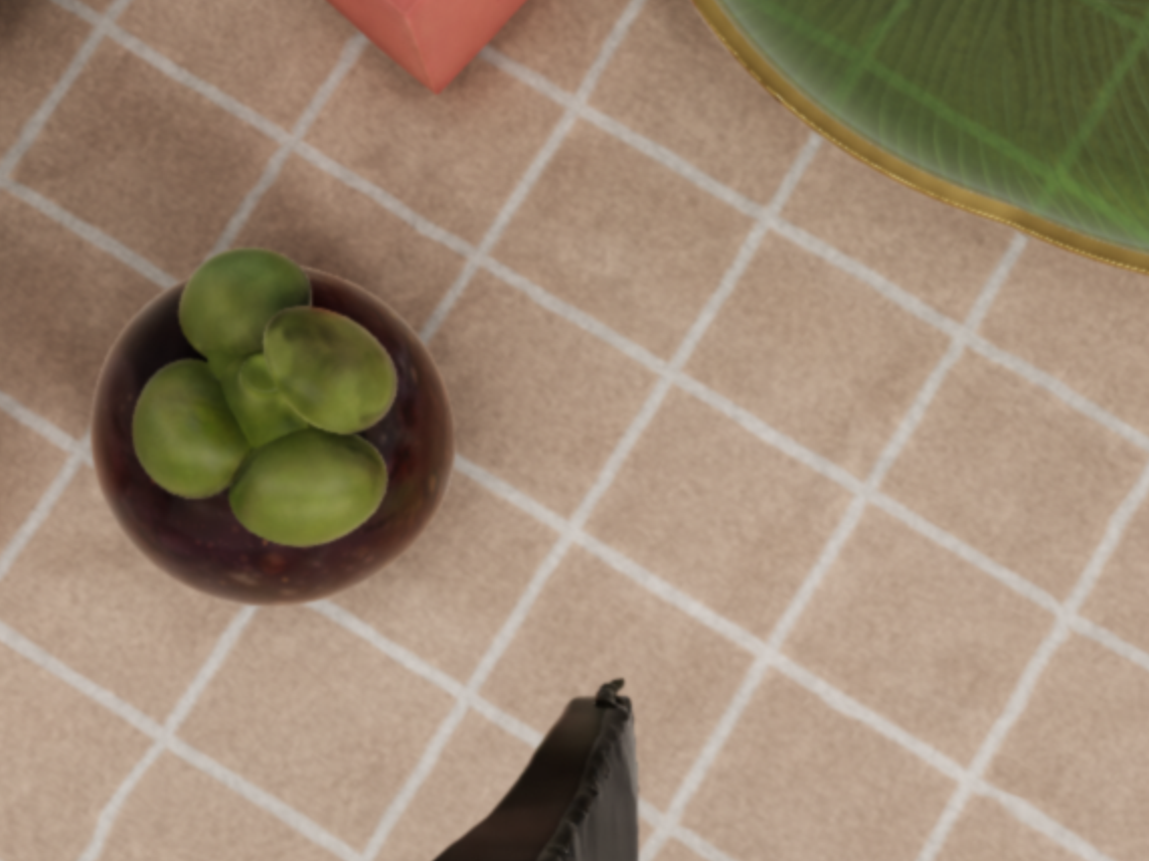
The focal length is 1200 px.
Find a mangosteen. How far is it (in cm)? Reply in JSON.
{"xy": [196, 439], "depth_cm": 18.5}
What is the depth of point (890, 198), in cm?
25.4
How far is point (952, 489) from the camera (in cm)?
24.9
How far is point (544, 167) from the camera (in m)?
0.257
